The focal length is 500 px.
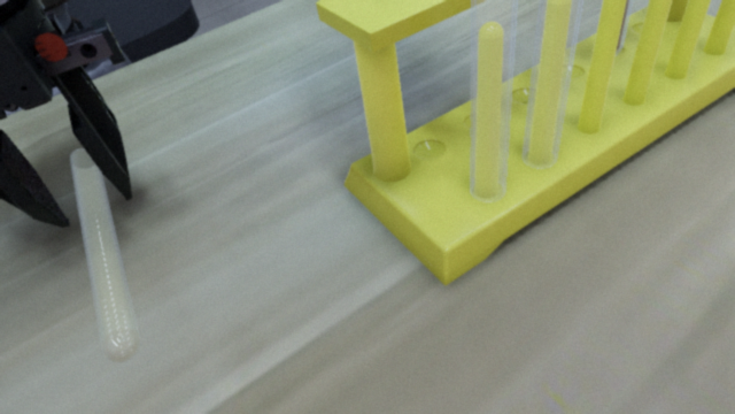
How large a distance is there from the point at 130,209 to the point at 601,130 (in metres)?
0.239

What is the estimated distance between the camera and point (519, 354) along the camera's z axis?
176mm

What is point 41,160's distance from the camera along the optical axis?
1.017 ft

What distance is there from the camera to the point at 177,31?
1150 mm

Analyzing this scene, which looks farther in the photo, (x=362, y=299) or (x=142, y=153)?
(x=142, y=153)

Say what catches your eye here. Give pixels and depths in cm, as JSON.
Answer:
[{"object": "clear test tube", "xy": [120, 309], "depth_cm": 20.0}]

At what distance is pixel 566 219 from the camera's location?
0.216 meters

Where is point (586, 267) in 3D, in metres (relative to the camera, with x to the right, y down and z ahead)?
(0.087, 0.024, 0.198)

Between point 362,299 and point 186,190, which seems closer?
point 362,299

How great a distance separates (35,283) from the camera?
236 mm

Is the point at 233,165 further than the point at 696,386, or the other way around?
the point at 233,165

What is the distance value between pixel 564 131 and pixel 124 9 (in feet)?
4.235

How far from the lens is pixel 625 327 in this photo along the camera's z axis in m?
0.178

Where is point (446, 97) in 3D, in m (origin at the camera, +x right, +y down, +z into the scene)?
(0.047, -0.065, 0.295)

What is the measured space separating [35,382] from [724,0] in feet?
1.155

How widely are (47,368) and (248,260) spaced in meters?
0.089

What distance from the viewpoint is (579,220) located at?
0.215 metres

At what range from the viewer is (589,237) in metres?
0.208
